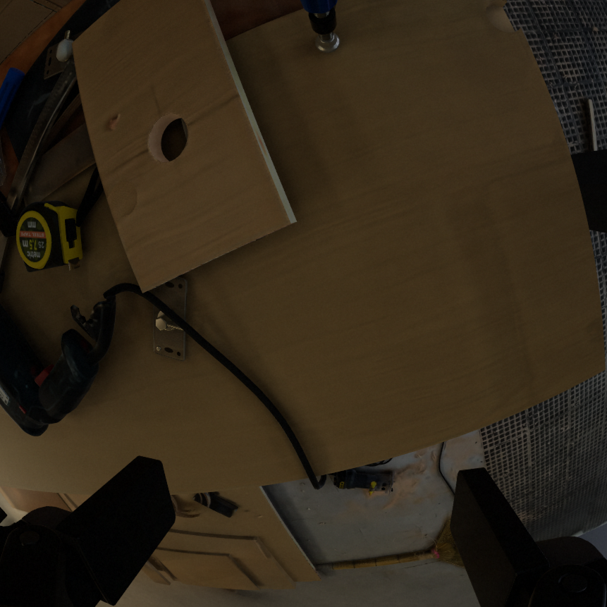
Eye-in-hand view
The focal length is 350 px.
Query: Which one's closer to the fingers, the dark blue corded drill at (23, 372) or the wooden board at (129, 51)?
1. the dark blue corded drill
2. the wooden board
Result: 2
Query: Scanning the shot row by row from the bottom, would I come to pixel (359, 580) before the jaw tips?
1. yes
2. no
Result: 1
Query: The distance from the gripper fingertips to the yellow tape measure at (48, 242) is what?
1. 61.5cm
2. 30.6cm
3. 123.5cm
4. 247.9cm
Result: 2
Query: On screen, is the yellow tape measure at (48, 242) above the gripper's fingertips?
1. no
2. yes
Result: 2
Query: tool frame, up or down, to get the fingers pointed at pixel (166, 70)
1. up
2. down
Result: 1
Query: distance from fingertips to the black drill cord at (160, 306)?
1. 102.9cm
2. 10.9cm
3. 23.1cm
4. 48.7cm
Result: 3
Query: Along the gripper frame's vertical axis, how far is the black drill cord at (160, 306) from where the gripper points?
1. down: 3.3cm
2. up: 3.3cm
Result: 2
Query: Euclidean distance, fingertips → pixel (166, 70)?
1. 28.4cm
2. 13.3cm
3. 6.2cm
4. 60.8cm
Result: 1
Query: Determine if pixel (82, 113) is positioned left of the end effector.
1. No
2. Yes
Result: 2
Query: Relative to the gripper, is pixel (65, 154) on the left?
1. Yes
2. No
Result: 1
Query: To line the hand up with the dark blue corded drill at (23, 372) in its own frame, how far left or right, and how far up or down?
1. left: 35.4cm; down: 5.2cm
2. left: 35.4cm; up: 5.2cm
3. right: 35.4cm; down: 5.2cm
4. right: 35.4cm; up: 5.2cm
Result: 1
